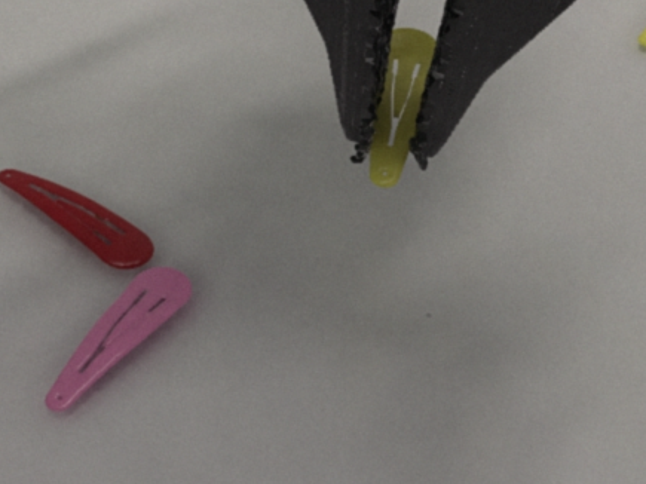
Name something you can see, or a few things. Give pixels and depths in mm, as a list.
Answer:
- pink hair clip (73, 386): 268 mm
- red hair clip (128, 257): 296 mm

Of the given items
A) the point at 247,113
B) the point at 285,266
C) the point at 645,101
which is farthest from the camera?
the point at 645,101

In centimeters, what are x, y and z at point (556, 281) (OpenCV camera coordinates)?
(5.4, 0.9, 31.0)

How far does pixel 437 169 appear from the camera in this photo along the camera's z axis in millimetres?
334

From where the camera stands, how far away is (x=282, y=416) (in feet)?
0.89

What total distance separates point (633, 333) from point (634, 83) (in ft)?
0.32

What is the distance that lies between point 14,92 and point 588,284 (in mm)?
150

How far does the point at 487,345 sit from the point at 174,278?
7.0cm

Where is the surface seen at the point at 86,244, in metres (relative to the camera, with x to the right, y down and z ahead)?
(-0.052, 0.000, 0.297)

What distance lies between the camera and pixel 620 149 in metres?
0.35

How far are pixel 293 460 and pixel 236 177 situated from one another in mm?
85

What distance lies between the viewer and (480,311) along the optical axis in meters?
0.30

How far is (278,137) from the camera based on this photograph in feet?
1.10

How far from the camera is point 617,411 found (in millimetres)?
283

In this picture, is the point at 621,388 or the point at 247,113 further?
the point at 247,113

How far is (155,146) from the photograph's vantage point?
1.079 feet

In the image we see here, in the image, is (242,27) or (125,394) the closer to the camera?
(125,394)

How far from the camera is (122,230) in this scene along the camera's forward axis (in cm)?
30.6
